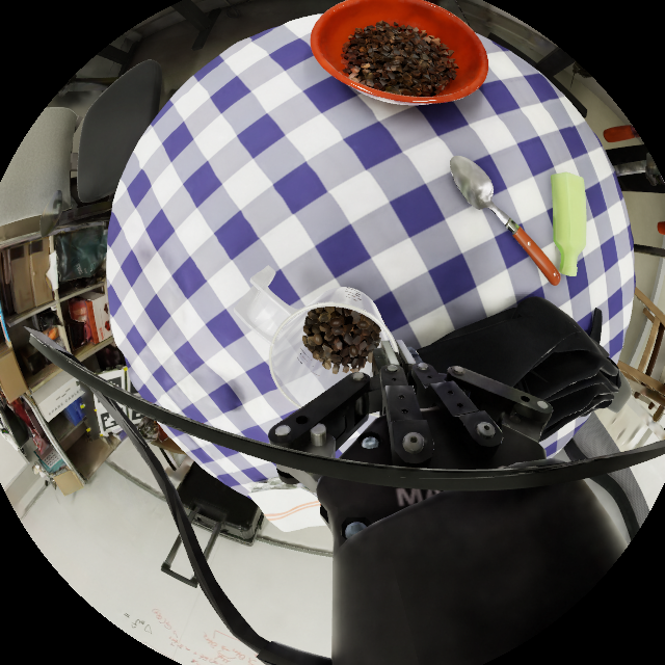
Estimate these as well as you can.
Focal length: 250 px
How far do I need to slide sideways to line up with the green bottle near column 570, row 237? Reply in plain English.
Around 215 mm right.
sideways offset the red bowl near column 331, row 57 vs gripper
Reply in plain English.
Probably 42 mm left.
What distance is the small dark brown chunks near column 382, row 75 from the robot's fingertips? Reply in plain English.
approx 271 mm
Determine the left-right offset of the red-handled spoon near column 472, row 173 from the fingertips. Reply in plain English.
Maybe 96 mm right.
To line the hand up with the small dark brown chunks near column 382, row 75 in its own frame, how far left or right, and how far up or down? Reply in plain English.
You'd move 9 mm right and 258 mm up.
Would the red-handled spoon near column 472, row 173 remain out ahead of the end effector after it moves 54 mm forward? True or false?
True
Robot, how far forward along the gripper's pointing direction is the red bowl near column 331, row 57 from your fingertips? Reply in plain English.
72 mm in the pointing direction.
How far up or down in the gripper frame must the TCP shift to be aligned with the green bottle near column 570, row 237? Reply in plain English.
109 mm up in the tool frame.
